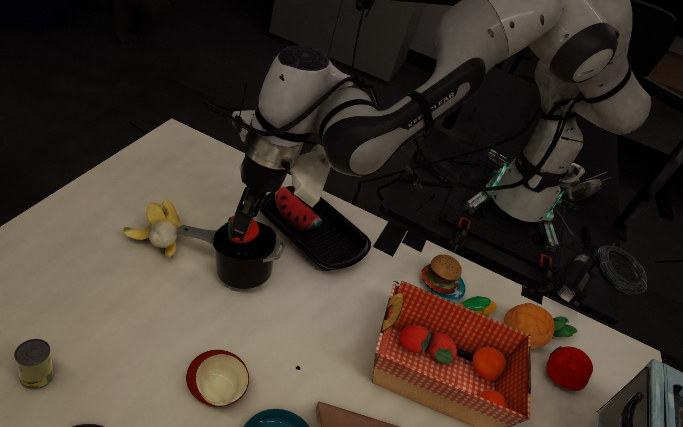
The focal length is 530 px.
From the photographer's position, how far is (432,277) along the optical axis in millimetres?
1112

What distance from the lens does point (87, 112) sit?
253.8cm

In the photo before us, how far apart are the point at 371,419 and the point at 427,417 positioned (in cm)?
10.9

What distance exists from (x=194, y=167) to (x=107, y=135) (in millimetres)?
1443

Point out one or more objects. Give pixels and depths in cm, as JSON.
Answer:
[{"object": "yellow banana plush", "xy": [163, 229], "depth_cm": 97.5}, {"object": "orange toy pineapple", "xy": [540, 333], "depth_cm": 103.1}, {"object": "small tin can", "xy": [40, 372], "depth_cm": 74.9}, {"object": "cream bowl", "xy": [211, 380], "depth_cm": 83.9}, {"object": "red fruit", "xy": [442, 355], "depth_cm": 96.0}, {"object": "black pot", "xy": [233, 262], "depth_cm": 93.8}]

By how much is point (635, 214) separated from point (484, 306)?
2.168ft

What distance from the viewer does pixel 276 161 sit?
814 mm

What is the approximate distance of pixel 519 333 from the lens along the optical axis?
3.171 ft

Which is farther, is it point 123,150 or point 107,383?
point 123,150

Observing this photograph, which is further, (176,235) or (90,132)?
(90,132)

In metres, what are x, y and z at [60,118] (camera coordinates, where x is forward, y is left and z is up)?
(2.451, 1.291, 0.435)

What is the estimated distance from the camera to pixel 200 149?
128.9cm

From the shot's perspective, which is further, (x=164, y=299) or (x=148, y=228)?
(x=148, y=228)

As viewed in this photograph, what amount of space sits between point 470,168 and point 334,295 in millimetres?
658

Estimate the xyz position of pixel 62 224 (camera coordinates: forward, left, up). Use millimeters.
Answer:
(1006, 527, -21)

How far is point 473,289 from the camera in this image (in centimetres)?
116.9

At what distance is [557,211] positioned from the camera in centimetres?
140.8

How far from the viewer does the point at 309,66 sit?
730 millimetres
